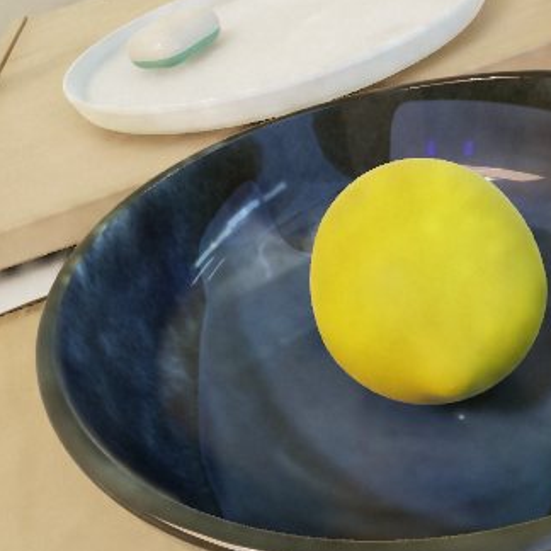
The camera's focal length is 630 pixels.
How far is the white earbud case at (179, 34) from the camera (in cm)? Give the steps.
Real size: about 6.2 cm
Edge pixels: (132, 63), (215, 13)
Size in pixels = sqrt((215 - 132)^2 + (63 - 13)^2) = 97 px
Depth = focal length * real size / size in pixels = 630 * 6.2 / 97 = 40.3 cm
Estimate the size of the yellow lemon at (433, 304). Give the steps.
Real size: about 6.5 cm
Edge pixels: (386, 163), (465, 399)
Size in pixels = sqrt((465 - 386)^2 + (399 - 163)^2) = 249 px
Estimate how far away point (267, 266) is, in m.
0.237
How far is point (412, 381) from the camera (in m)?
0.148
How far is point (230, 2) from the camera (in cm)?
48.3
